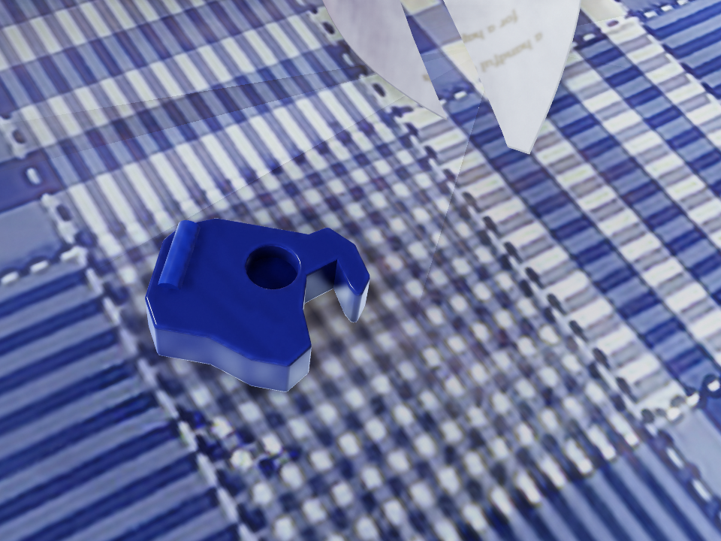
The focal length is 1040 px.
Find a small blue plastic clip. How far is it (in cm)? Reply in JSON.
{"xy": [226, 297], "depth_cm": 16.2}
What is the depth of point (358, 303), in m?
0.17
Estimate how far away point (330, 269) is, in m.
0.17
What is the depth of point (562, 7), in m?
0.21
